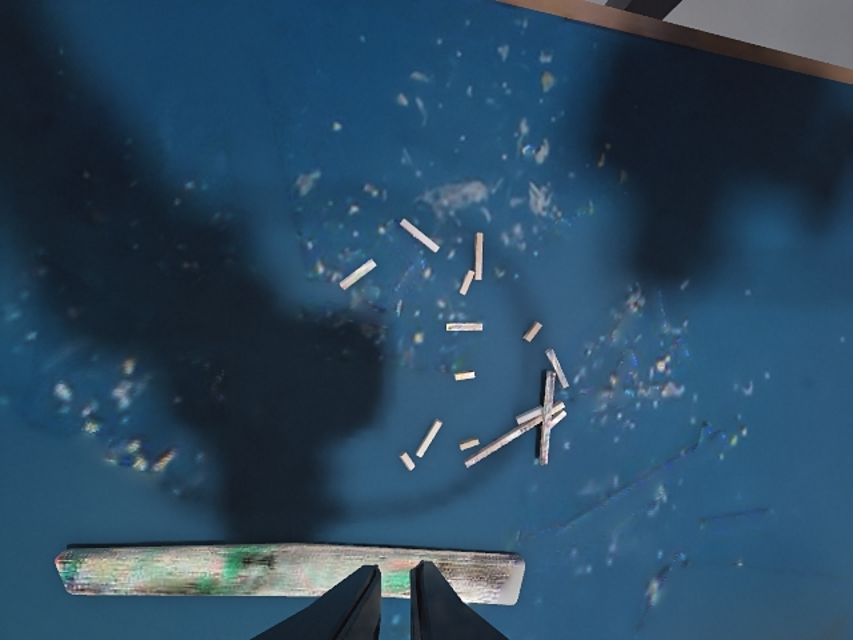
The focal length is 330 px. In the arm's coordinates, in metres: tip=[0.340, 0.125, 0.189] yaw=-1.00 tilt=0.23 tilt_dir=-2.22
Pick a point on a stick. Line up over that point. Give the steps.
Stick: pixel (479, 456)
Where the gripper would land: (400, 425)
Offset right in the image: about 0.047 m
Offset up in the image: about -0.019 m
Image right, in the arm's axes = (cos(yaw), sin(yaw)) = (cos(-1.00), sin(-1.00)) = (0.540, -0.841)
Image up, in the arm's axes = (-sin(yaw), cos(yaw)) = (0.841, 0.540)
Move = offset right * image right + offset up * image up = 0.047 * (0.540, -0.841) + (-0.019) * (0.841, 0.540) = (0.009, -0.050) m
New position = tip + move = (0.340, 0.125) + (0.009, -0.050) = (0.349, 0.075) m
Distance to move = sqrt(0.009^2 + (-0.050)^2) = 0.051 m
Lined up before moving (within 0.02 m)? 0.051 >= 0.02, so no
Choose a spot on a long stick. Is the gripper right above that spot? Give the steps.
Long stick: pixel (545, 426)
Where the gripper would land: (400, 425)
Offset right in the image: about 0.085 m
Offset up in the image: about 0.001 m
Image right, in the arm's axes = (cos(yaw), sin(yaw)) = (cos(-1.00), sin(-1.00)) = (0.540, -0.841)
Image up, in the arm's axes = (-sin(yaw), cos(yaw)) = (0.841, 0.540)
Move = offset right * image right + offset up * image up = 0.085 * (0.540, -0.841) + 0.001 * (0.841, 0.540) = (0.047, -0.071) m
New position = tip + move = (0.340, 0.125) + (0.047, -0.071) = (0.387, 0.054) m
Distance to move = sqrt(0.047^2 + (-0.071)^2) = 0.085 m
Lined up (within 0.02 m)? 0.085 >= 0.02, so no
